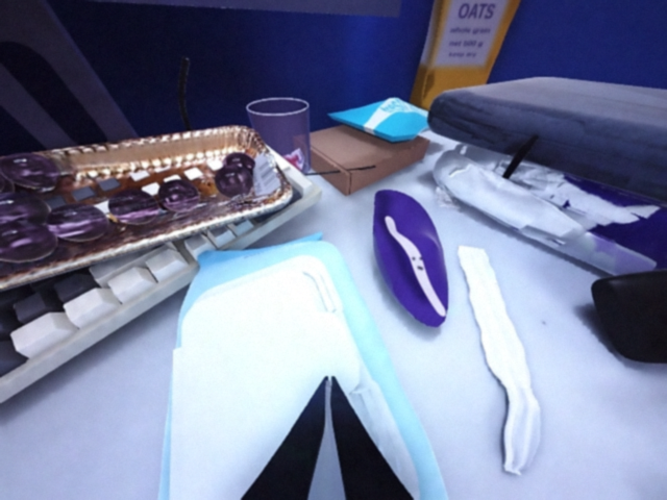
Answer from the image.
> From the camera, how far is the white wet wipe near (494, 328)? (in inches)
6.1
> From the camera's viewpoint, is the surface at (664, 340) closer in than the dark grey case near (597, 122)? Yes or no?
yes
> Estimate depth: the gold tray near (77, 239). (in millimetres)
123
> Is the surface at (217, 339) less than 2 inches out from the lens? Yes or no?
no
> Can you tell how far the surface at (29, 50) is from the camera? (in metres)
0.138
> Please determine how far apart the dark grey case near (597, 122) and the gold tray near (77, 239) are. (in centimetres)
40.5
